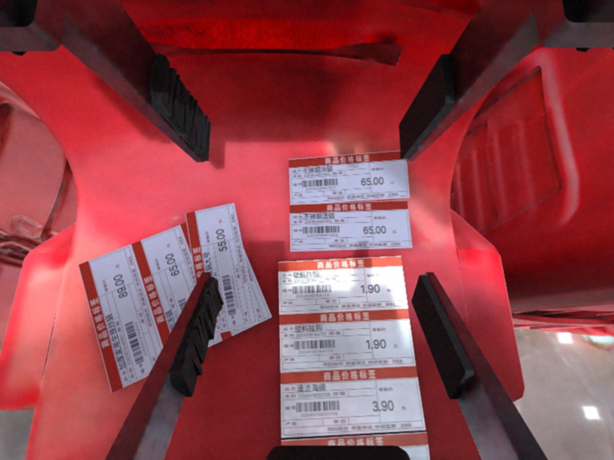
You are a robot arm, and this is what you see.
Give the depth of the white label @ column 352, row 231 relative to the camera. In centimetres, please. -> 21.8
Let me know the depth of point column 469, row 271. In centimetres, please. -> 21.1
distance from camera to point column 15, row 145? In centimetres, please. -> 25.6
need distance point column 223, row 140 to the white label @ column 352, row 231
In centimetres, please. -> 12.9
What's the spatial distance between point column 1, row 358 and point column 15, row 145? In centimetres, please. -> 18.6
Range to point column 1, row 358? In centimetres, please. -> 19.2
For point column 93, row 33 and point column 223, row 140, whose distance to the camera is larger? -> point column 223, row 140
